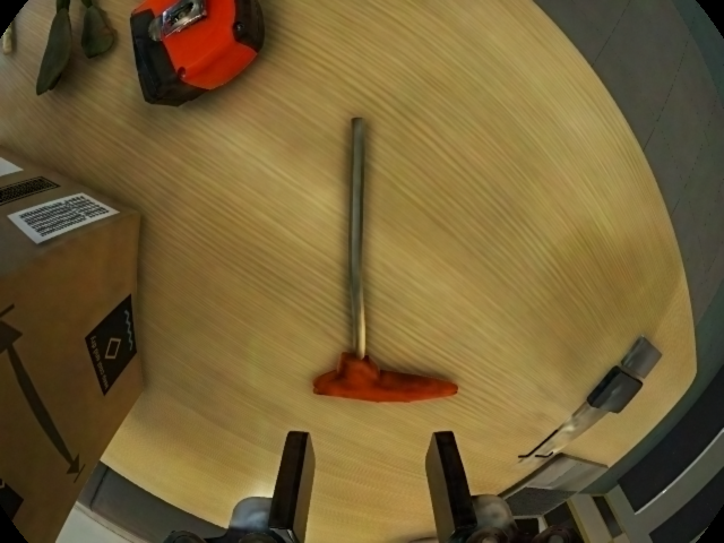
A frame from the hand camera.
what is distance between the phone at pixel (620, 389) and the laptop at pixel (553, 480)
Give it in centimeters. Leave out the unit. 22.3
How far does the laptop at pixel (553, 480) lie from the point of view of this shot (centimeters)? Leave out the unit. 34.5
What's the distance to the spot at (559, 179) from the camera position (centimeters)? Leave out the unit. 17.7
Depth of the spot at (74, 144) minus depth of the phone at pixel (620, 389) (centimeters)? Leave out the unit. -10.9
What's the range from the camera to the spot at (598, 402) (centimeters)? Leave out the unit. 26.2
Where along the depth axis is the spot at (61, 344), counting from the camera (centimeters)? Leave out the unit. 11.2
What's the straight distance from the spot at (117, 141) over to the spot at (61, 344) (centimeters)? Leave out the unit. 15.0
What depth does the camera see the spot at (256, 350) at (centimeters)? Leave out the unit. 22.5
